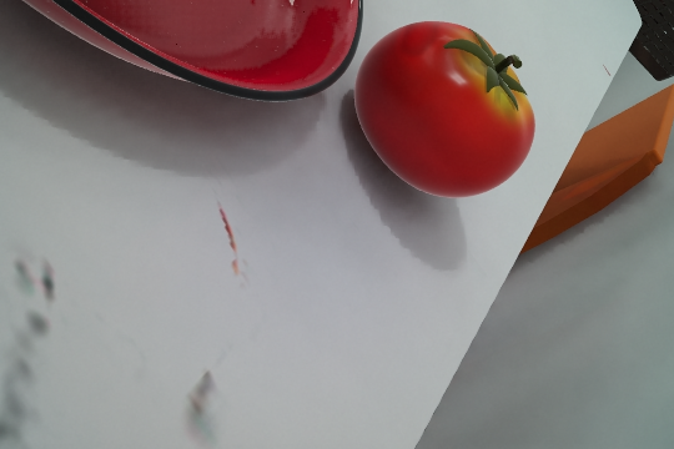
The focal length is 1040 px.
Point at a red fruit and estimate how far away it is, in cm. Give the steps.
Location: (482, 117)
Opposite edges: (422, 21), (465, 196)
Size in pixels = √((465 - 422)² + (196 - 21)²) = 180 px
Real size ≈ 6.9 cm
Distance = focal length · real size / size in pixels = 1040 · 6.9 / 180 = 39.9 cm
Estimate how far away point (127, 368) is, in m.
0.251
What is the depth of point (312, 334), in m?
0.320
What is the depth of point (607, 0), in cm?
93.0
